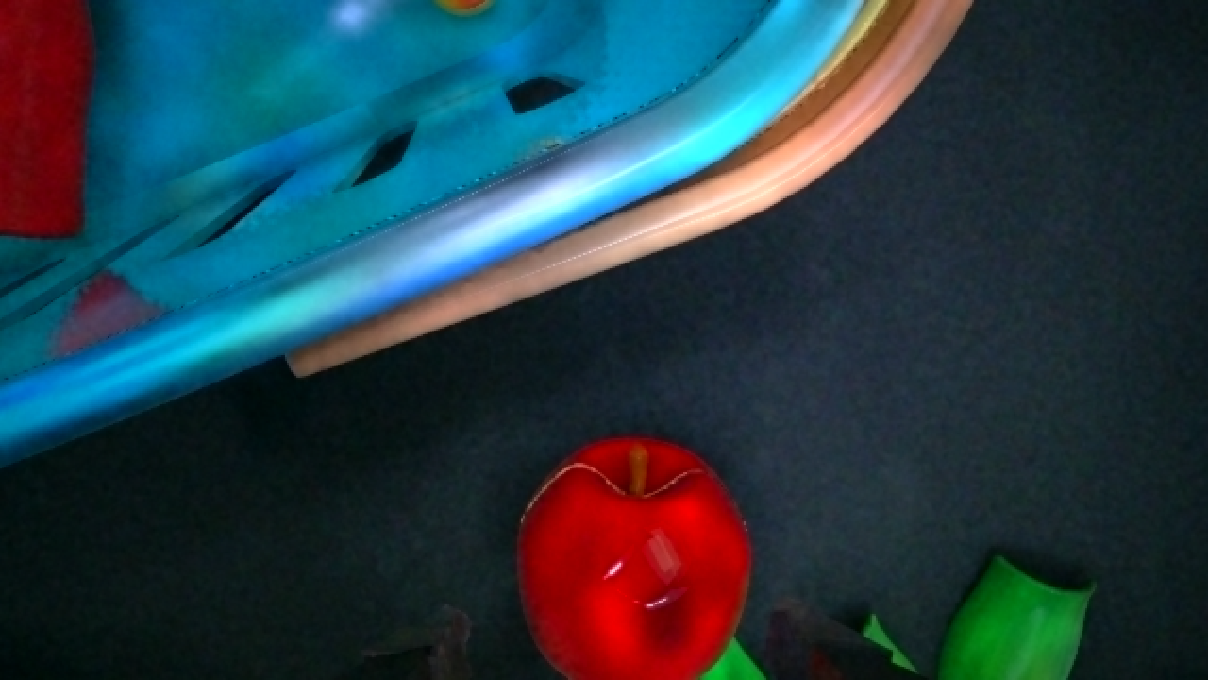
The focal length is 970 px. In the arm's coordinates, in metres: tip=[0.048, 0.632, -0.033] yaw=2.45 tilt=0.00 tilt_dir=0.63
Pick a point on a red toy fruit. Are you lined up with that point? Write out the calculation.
Red toy fruit: pixel (644, 461)
Spot straight below the gripper: (617, 598)
Error right in the picture ~ 0.005 m
Error up in the picture ~ 0.036 m
Picture right, in the arm's axes = (cos(yaw), sin(yaw)) = (cos(2.45), sin(2.45)) = (-0.770, 0.638)
Picture up, in the arm's axes = (-sin(yaw), cos(yaw)) = (-0.638, -0.770)
Move = error right * picture right + error up * picture up = 0.005 * (-0.770, 0.638) + 0.036 * (-0.638, -0.770) = (-0.027, -0.025) m
Target = tip + move = (0.048, 0.632) + (-0.027, -0.025) = (0.021, 0.607) m
Distance to move = sqrt((-0.027)**2 + (-0.025)**2) = 0.037 m
Lined up (within 0.02 m)? 0.037 >= 0.02, so no
